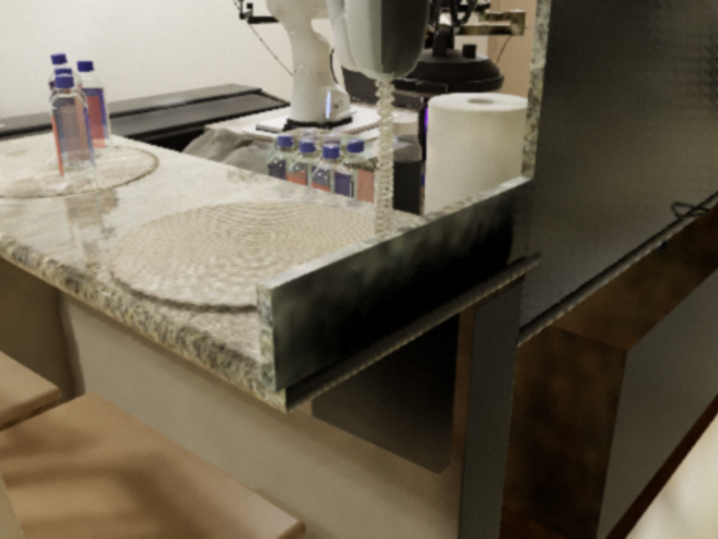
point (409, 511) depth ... 4 feet
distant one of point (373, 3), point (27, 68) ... Point (27, 68)
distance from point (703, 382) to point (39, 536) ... 6 feet
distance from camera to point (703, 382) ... 7 feet
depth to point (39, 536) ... 3 feet
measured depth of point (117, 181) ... 4 feet
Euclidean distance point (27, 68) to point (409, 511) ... 8 feet
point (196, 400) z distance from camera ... 5 feet
